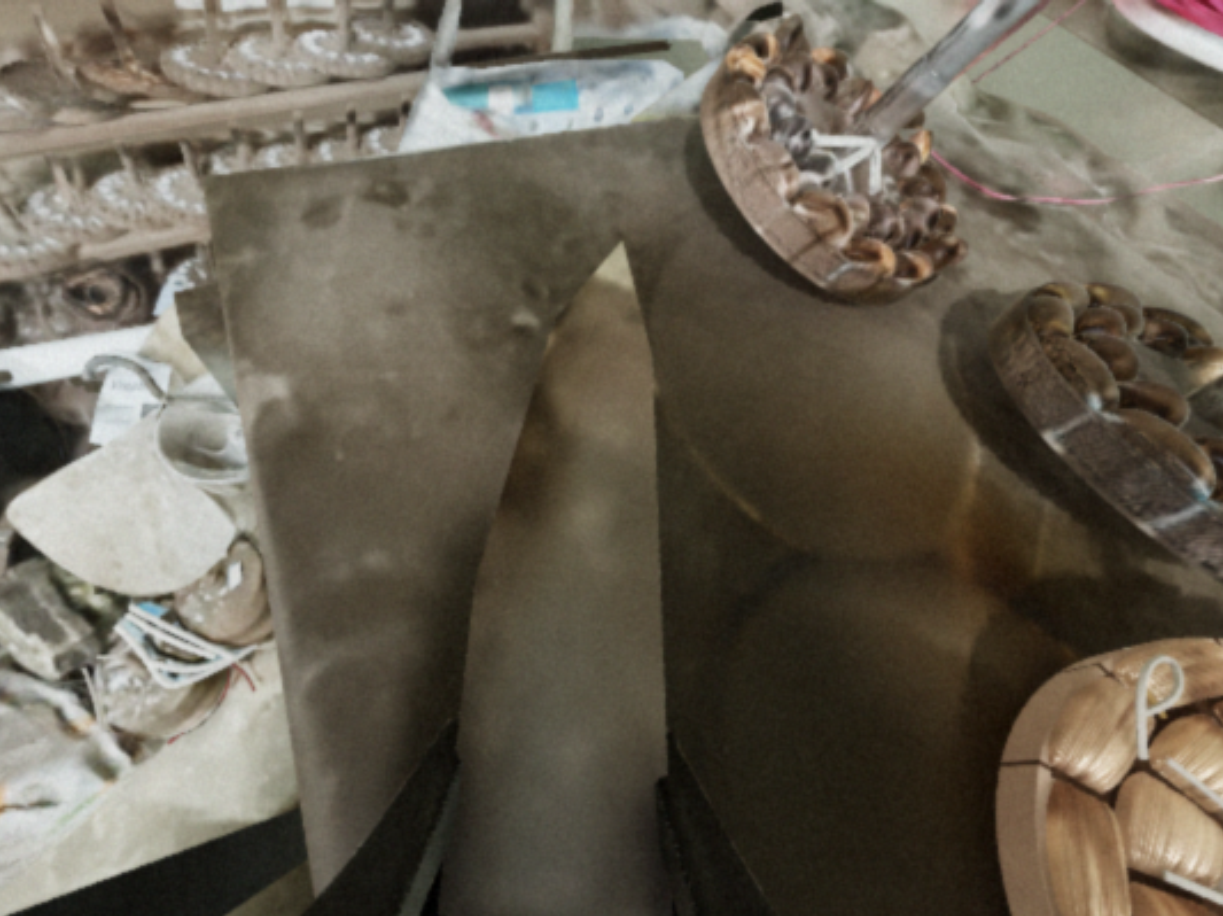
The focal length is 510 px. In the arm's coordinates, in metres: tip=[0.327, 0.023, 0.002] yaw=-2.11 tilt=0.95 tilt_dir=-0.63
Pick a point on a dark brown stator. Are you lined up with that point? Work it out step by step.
Dark brown stator: at (1208, 462)
Where the gripper would land if lowered vertically: (533, 743)
Gap right in the picture ~ 0.189 m
Gap up in the picture ~ 0.080 m
Picture right, in the arm's axes = (cos(yaw), sin(yaw)) = (cos(-2.11), sin(-2.11)) = (-0.513, -0.858)
Picture up, in the arm's axes = (-sin(yaw), cos(yaw)) = (0.858, -0.513)
Move = gap right * picture right + gap up * picture up = 0.189 * (-0.513, -0.858) + 0.080 * (0.858, -0.513) = (-0.028, -0.203) m
New position = tip + move = (0.327, 0.023) + (-0.028, -0.203) = (0.299, -0.180) m
Length of the move = sqrt((-0.028)**2 + (-0.203)**2) = 0.205 m
Lined up (within 0.02 m)? 0.205 >= 0.02, so no
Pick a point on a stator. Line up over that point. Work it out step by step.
Stator: at (767, 95)
Where the gripper would land if lowered vertically: (533, 743)
Gap right in the picture ~ 0.079 m
Gap up in the picture ~ 0.242 m
Picture right, in the arm's axes = (cos(yaw), sin(yaw)) = (cos(-2.11), sin(-2.11)) = (-0.513, -0.858)
Picture up, in the arm's axes = (-sin(yaw), cos(yaw)) = (0.858, -0.513)
Move = gap right * picture right + gap up * picture up = 0.079 * (-0.513, -0.858) + 0.242 * (0.858, -0.513) = (0.167, -0.192) m
New position = tip + move = (0.327, 0.023) + (0.167, -0.192) = (0.494, -0.169) m
Length of the move = sqrt(0.167**2 + (-0.192)**2) = 0.254 m
Lined up before the move (within 0.02 m)? 0.254 >= 0.02, so no
